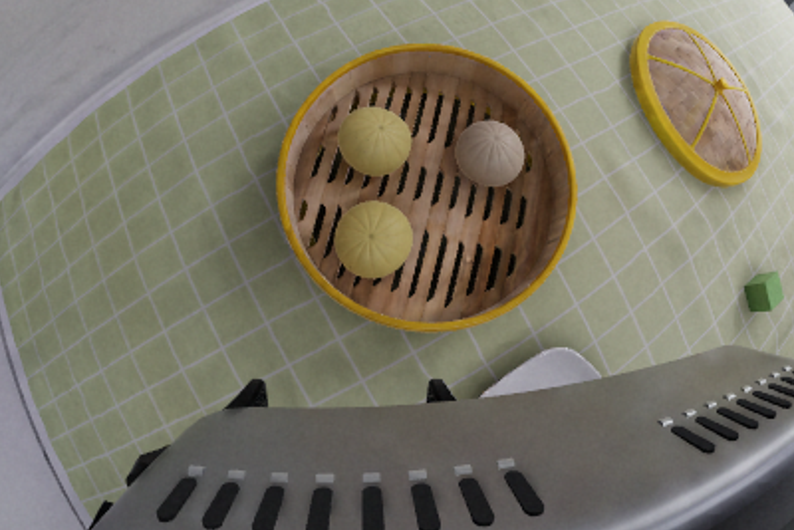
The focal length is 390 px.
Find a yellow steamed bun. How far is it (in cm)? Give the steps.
Pixel: (368, 245)
Opposite edges: (345, 266), (400, 211)
Span in pixels = sqrt((400 - 345)^2 + (266 - 211)^2) = 78 px
Physical span: about 5.3 cm
Depth = focal length * physical span / span in pixels = 390 * 5.3 / 78 = 26.5 cm
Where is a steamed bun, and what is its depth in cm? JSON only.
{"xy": [503, 161], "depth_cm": 26.3}
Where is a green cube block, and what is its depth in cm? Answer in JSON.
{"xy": [763, 300], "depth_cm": 26.4}
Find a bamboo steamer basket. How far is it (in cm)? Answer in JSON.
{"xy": [380, 82], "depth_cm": 31.4}
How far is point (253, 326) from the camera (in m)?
0.313
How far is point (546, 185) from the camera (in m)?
0.293
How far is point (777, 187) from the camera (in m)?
0.306
